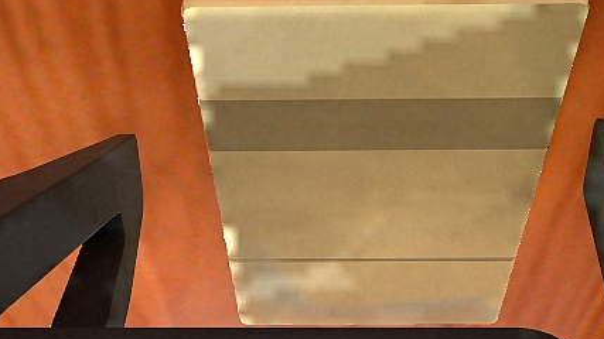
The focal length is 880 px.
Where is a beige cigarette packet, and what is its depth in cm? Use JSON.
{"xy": [327, 147], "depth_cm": 13.2}
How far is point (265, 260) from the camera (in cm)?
15.8
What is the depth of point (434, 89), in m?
0.122
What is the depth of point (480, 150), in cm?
13.2
